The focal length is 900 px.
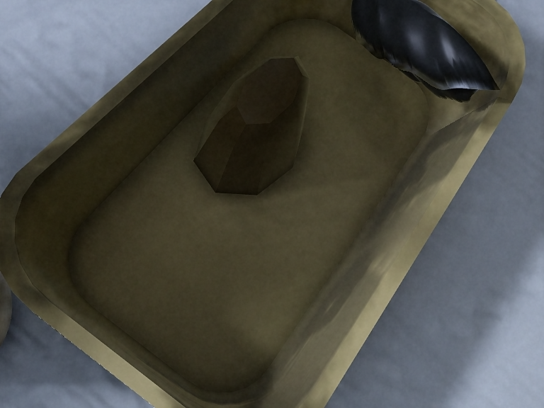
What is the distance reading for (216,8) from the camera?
29.0 centimetres

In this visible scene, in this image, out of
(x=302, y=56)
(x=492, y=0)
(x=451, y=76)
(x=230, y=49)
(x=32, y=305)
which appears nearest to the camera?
(x=32, y=305)

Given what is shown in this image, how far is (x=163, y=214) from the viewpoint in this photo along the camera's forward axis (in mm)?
324

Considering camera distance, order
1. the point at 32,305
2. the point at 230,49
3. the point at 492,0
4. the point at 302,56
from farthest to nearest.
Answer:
the point at 302,56 > the point at 230,49 > the point at 492,0 > the point at 32,305

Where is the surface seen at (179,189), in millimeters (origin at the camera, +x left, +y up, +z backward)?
(34, 5, -327)

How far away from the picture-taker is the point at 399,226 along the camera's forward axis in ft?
0.966

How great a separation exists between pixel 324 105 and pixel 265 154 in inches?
2.25

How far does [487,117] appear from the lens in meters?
0.291

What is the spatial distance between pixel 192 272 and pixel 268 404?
0.062m

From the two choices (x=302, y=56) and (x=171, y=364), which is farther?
(x=302, y=56)

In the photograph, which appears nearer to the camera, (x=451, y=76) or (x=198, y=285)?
(x=451, y=76)

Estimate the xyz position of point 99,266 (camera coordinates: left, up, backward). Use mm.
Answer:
(61, -22, -315)

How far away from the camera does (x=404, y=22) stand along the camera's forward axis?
0.288 meters

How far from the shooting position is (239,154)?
0.293m

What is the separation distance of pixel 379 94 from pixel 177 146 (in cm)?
8.1

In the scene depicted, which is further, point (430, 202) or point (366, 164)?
point (366, 164)

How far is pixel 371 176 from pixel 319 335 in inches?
2.95

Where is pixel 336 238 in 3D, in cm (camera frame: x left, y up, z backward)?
(-2.4, -1.3, -33.1)

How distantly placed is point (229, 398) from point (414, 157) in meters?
0.113

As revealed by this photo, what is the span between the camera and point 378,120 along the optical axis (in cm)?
34.6

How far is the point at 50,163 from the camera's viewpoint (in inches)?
10.47

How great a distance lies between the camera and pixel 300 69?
11.46 inches

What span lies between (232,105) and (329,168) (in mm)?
65
